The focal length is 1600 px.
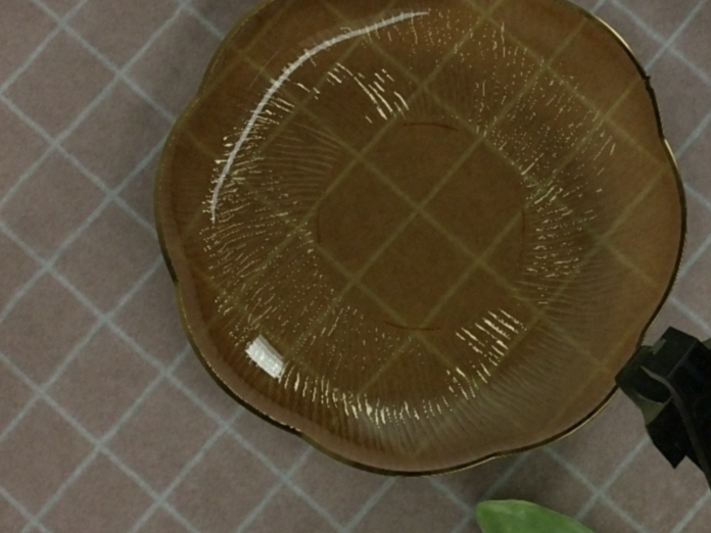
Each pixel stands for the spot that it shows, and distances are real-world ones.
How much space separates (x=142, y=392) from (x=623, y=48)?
284 mm

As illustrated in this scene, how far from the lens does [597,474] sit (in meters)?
0.764

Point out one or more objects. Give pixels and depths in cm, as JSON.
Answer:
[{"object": "amber orange plate", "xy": [445, 271], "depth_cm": 78.1}]

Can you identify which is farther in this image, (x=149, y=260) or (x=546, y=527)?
(x=149, y=260)

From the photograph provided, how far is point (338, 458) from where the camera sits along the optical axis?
2.404 ft

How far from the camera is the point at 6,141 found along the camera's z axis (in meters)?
0.804

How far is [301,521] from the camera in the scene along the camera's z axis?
0.768m

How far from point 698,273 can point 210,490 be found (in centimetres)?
26.0

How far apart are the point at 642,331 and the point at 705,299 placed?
5.4 centimetres

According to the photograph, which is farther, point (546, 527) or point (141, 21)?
point (141, 21)

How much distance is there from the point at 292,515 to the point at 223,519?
0.110ft

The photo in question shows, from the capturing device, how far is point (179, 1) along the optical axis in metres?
0.811

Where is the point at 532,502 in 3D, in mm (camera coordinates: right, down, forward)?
(85, 114, 765)

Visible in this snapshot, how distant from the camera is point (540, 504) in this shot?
0.764 meters

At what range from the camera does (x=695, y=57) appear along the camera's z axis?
0.793 metres

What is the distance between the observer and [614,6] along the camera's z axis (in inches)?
31.48

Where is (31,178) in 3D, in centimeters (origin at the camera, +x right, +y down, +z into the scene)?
(-16.1, -4.4, 80.0)
